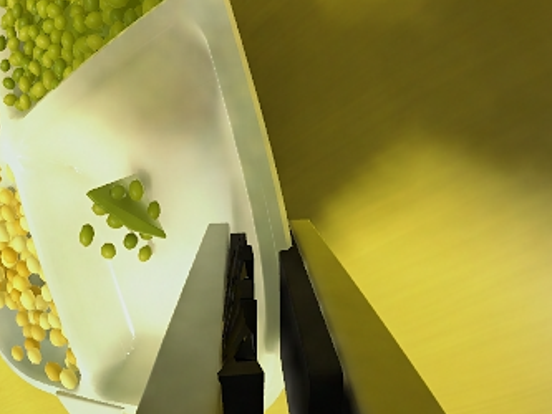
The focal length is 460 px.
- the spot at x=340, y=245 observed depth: 12 centimetres
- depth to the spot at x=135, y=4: 9 centimetres
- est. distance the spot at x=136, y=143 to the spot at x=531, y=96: 9 centimetres
